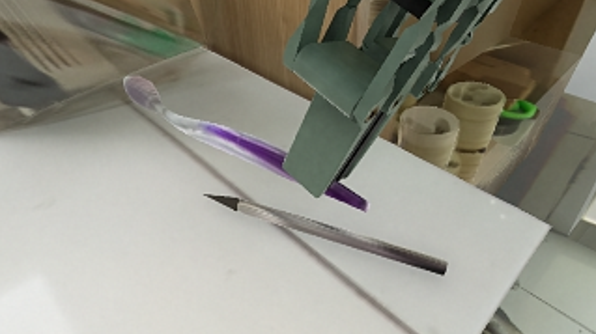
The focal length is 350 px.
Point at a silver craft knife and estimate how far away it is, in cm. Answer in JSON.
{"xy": [421, 260], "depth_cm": 17.8}
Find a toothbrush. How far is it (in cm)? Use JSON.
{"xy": [227, 135], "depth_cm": 18.6}
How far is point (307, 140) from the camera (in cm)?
14.5
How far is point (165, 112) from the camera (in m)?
0.211
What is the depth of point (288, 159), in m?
0.156
